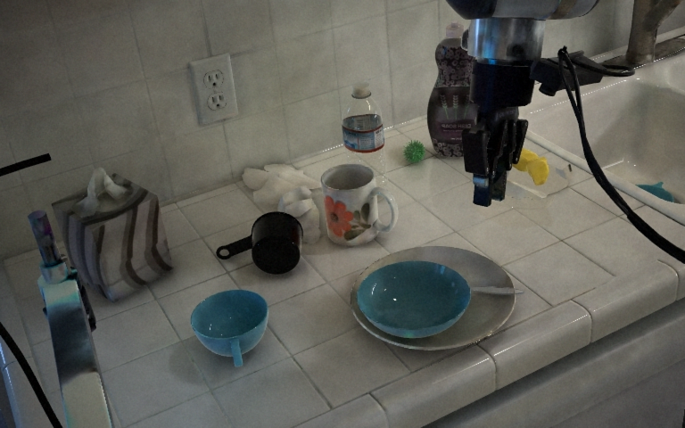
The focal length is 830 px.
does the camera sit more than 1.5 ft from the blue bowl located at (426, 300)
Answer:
yes
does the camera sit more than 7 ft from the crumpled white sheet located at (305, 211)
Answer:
no
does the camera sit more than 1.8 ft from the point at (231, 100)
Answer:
yes
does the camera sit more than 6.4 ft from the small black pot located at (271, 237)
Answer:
no
